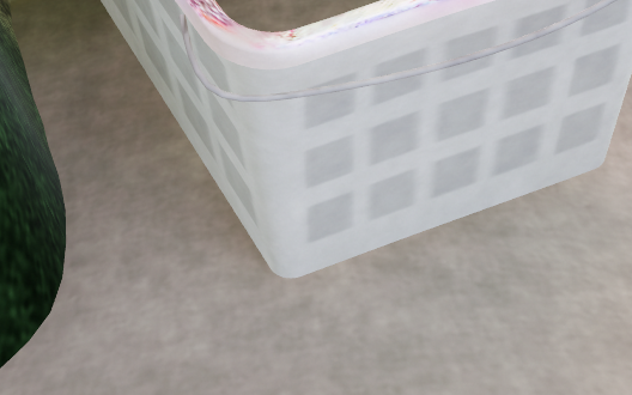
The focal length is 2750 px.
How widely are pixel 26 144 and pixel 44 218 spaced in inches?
2.82

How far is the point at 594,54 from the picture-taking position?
2.434 metres

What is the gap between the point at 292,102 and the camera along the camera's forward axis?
2301 millimetres

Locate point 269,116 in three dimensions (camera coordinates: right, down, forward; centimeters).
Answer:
(-3.9, -6.8, 231.3)

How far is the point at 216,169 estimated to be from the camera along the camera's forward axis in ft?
8.410

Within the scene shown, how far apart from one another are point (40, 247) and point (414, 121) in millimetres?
366

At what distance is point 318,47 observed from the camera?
2.222m

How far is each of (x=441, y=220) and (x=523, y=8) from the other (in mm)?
282

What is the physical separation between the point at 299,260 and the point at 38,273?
0.236 meters

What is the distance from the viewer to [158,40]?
8.362 feet

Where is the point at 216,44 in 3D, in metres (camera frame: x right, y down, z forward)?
(-0.081, -0.124, 2.228)

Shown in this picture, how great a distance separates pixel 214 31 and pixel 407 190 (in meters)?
0.333

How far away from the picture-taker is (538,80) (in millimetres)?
2430

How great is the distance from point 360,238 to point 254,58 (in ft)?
1.125

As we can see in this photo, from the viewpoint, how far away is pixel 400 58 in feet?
7.608

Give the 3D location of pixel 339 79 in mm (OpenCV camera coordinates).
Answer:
(20, -99, 2304)

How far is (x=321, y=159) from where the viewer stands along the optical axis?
2.384 meters

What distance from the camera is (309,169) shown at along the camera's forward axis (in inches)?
94.00
